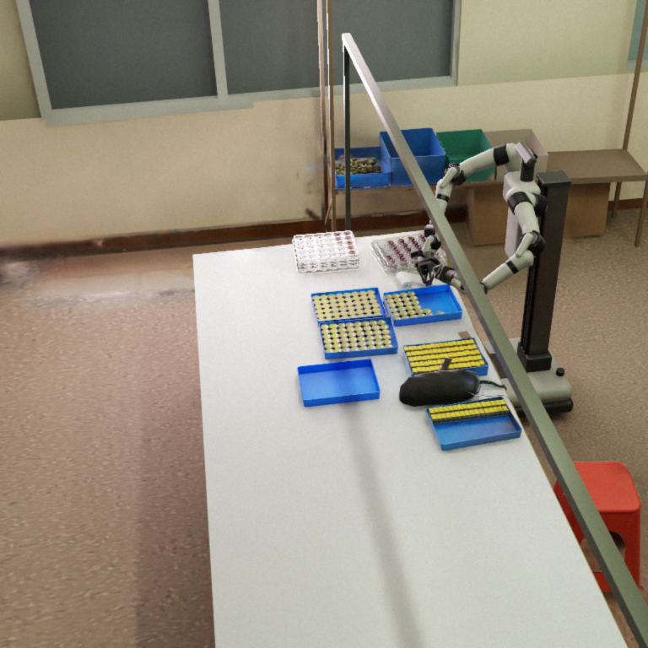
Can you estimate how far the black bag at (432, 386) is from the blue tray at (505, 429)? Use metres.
0.32 m

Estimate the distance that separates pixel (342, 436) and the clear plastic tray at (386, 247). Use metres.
1.32 m

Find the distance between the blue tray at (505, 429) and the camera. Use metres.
3.54 m

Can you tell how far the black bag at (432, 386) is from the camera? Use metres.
3.64 m

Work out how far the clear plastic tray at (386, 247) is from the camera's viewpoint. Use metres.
4.58 m

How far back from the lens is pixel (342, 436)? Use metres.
3.55 m

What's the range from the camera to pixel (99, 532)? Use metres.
4.16 m

